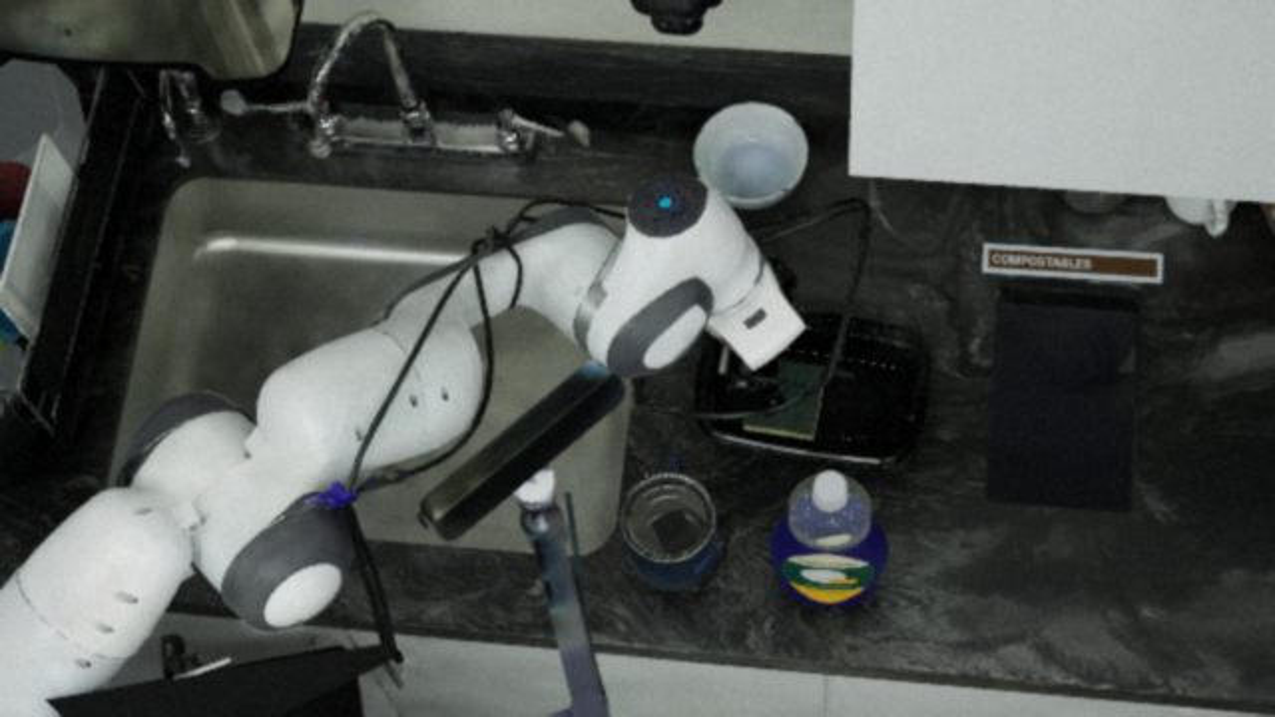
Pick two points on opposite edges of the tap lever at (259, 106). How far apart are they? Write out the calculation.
Physical span ≈ 7.3 cm
Endpoints: (221, 100), (288, 111)
Span in the image = sqrt((288 - 221)^2 + (111 - 100)^2) = 68 px
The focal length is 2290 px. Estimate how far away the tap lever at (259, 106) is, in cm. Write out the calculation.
Depth = focal length * physical span / span in the image = 2290 * 7.3 / 68 = 245.8 cm
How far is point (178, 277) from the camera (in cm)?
255.1
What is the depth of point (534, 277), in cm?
201.8
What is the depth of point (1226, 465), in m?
2.26
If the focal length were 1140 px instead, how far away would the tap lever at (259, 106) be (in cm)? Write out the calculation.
Depth = focal length * physical span / span in the image = 1140 * 7.3 / 68 = 122.4 cm
